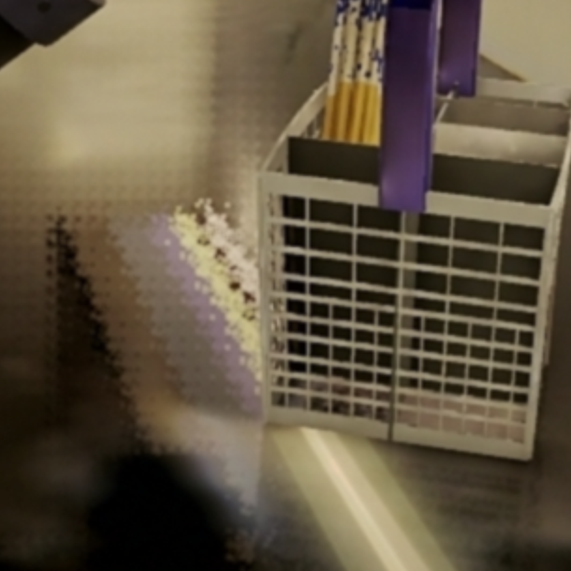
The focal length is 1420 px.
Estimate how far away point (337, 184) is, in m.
0.625
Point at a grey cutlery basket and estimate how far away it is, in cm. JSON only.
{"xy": [409, 292], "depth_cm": 63.6}
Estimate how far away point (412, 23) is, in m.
0.603
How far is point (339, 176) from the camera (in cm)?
68.5
